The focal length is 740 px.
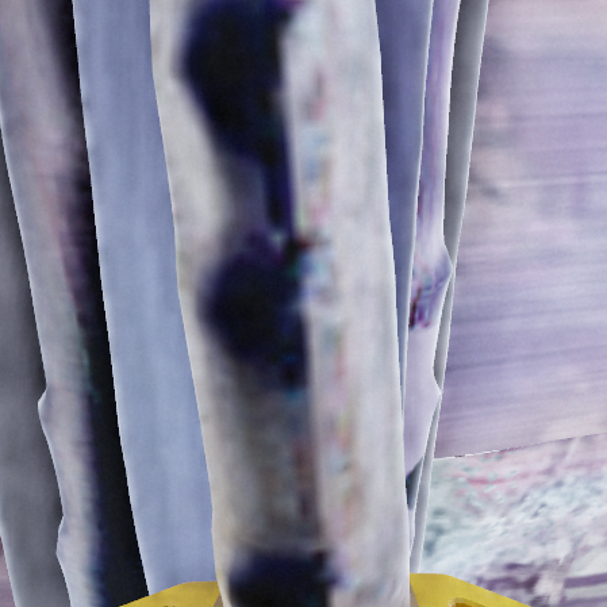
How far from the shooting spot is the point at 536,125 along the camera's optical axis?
0.162 metres

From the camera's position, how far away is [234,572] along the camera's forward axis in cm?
6.7

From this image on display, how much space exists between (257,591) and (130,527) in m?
0.072

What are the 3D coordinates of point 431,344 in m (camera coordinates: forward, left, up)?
(0.135, -0.024, -0.008)

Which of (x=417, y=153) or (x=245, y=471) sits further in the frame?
(x=417, y=153)

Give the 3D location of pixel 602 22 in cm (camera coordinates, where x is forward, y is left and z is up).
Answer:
(15.7, -6.4, 6.0)

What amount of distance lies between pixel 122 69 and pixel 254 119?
0.135 feet

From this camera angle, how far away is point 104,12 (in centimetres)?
8.4

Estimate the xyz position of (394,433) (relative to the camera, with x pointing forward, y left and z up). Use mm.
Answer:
(66, -8, -12)

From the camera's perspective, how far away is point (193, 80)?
0.169 feet

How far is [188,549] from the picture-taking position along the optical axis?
4.55 inches

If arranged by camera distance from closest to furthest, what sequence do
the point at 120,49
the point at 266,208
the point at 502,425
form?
the point at 266,208 → the point at 120,49 → the point at 502,425

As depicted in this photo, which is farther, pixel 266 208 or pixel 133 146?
pixel 133 146

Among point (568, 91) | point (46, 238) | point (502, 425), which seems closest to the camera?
point (46, 238)

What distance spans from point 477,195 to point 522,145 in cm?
1.5

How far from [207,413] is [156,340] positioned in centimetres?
3.8

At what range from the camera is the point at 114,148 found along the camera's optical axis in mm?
90

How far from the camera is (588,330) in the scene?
190mm

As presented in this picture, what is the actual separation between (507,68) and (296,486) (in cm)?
12.2

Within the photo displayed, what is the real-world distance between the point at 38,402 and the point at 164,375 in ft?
0.130

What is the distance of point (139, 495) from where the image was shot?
0.114m

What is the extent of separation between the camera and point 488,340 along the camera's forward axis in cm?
18.3

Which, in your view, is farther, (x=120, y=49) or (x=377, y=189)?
(x=120, y=49)
